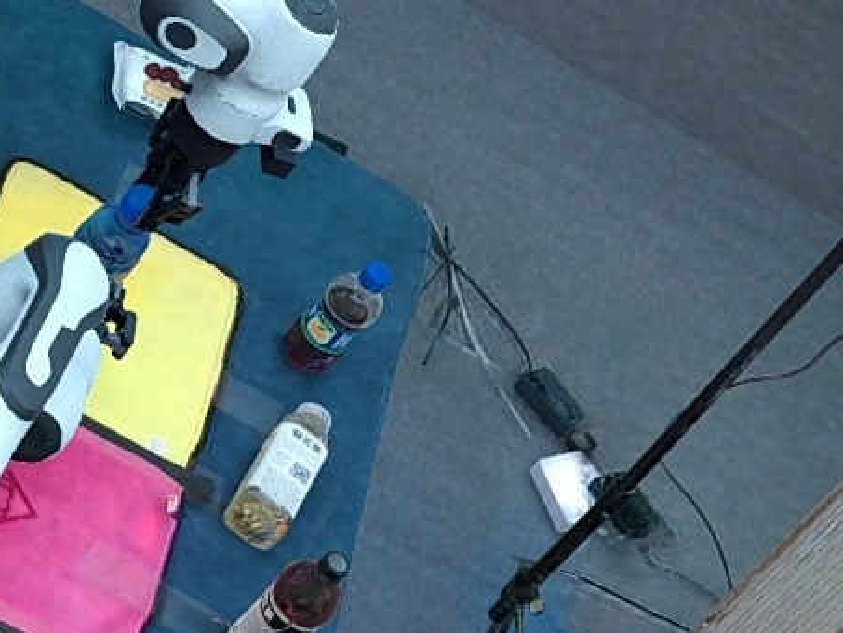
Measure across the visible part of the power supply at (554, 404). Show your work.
Real size ≈ 9.6 cm
Endpoints: (527, 374), (574, 427)
Size in pixels = √((574 − 527)² + (427 − 374)²) = 71 px
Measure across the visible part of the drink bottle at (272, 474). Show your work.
Real size ≈ 6.5 cm
Endpoints: (253, 463), (305, 493)
Size in pixels = √((305 − 253)² + (493 − 463)²) = 60 px
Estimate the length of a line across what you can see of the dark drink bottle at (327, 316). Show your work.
Real size ≈ 5.3 cm
Endpoints: (314, 305), (351, 339)
Size in pixels = √((351 − 314)² + (339 − 305)²) = 50 px
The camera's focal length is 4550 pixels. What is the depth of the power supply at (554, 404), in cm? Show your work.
Depth = focal length × real size ÷ size in pixels = 4550 × 9.6 ÷ 71 = 615.2 cm
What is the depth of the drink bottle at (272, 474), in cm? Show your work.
Depth = focal length × real size ÷ size in pixels = 4550 × 6.5 ÷ 60 = 492.9 cm
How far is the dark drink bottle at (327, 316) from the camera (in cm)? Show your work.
Depth = focal length × real size ÷ size in pixels = 4550 × 5.3 ÷ 50 = 482.3 cm
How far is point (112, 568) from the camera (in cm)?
450.5
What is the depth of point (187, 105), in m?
4.366
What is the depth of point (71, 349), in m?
4.227
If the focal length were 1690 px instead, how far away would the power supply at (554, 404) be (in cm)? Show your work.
Depth = focal length × real size ÷ size in pixels = 1690 × 9.6 ÷ 71 = 228.5 cm
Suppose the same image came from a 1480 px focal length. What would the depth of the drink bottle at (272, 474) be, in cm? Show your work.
Depth = focal length × real size ÷ size in pixels = 1480 × 6.5 ÷ 60 = 160.3 cm
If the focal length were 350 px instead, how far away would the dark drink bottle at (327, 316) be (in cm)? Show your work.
Depth = focal length × real size ÷ size in pixels = 350 × 5.3 ÷ 50 = 37.1 cm
